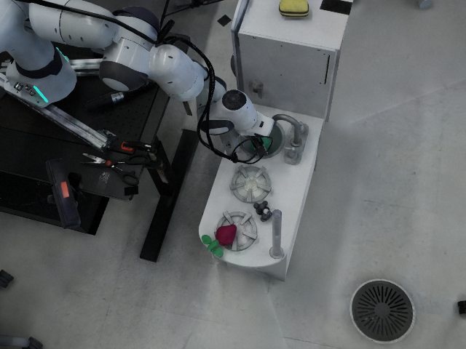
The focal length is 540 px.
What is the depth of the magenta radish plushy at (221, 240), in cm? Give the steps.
True size ≈ 10.1 cm
Opposite edges: (206, 248), (235, 234)
Size in pixels = √((235 − 206)² + (248 − 234)²) = 32 px
Depth = focal length × true size ÷ size in pixels = 540 × 10.1 ÷ 32 = 170.4 cm
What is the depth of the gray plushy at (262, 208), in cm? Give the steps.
True size ≈ 5.7 cm
Opposite edges: (260, 203), (268, 219)
Size in pixels = √((268 − 260)² + (219 − 203)²) = 18 px
Depth = focal length × true size ÷ size in pixels = 540 × 5.7 ÷ 18 = 171.0 cm
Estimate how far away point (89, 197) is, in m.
2.176
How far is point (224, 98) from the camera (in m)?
1.579
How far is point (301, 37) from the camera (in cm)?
157.4
